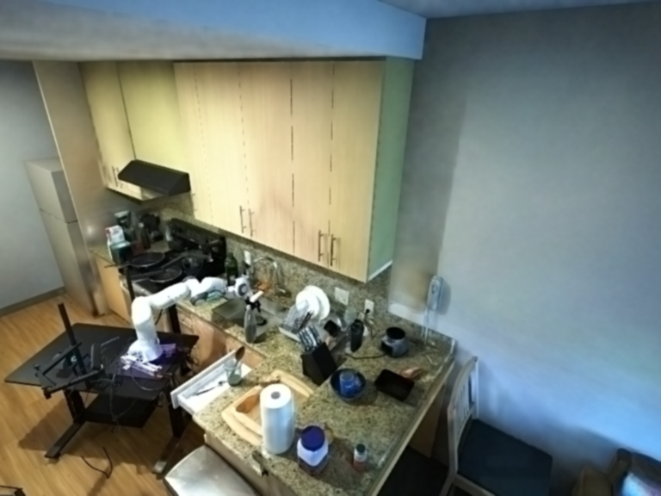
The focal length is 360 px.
the camera and the large white plate at (x=322, y=308) less than 3 m apart? (yes/no) -> Yes.
the camera and the frying pan at (x=154, y=258) less than 1 m apart? (yes/no) -> No.
the camera and the white paper towel roll at (x=281, y=425) less than 2.4 m apart? (yes/no) -> Yes.
the camera and the black box at (x=386, y=381) less than 4 m apart? (yes/no) -> Yes.
the camera and the wooden cutting board at (x=255, y=438) less than 1 m apart? (yes/no) -> No.
the camera and the spot at (x=493, y=176) less than 4 m apart? (yes/no) -> Yes.
From this vantage point, how far off is the spot at (x=392, y=141)? Roughly is fine. -> I'd say 1.8 m.
Estimate the real-world distance between the white paper towel roll at (x=281, y=425) and the large white plate at (x=322, y=308). Roughly is fine. -> Around 1.1 m, point to point.
